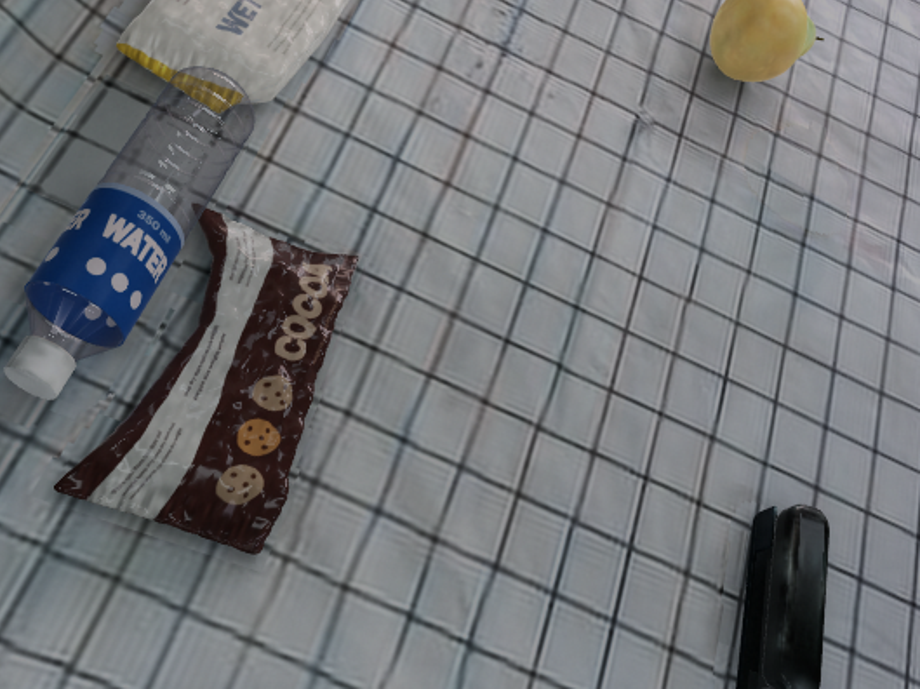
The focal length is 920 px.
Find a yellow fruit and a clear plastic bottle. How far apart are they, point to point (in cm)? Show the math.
Yellow fruit: at (783, 37), depth ≈ 69.5 cm
Clear plastic bottle: at (209, 108), depth ≈ 55.2 cm
Gap in the image plane ≈ 42.0 cm
Depth gap = 69.5 − 55.2 = 14.3 cm
Total distance = √(gap in the image plane² + depth gap²) = √(42.0² + 14.3²) = 44.4 cm
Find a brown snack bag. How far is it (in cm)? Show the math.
Pixel: (272, 293)
Edges: (160, 523), (254, 231)
Apparent span = √((254 − 160)² + (523 − 231)²) = 307 px
Real span ≈ 18.7 cm
Depth = focal length × real span ÷ apparent span = 920 × 18.7 ÷ 307 = 56.0 cm
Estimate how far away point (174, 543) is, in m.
0.497
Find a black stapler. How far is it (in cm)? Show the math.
Pixel: (790, 540)
Edges: (744, 594), (825, 599)
Apparent span = √((825 − 744)² + (599 − 594)²) = 81 px
Real span ≈ 4.6 cm
Depth = focal length × real span ÷ apparent span = 920 × 4.6 ÷ 81 = 52.2 cm
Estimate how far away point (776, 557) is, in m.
0.544
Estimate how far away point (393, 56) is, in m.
0.679
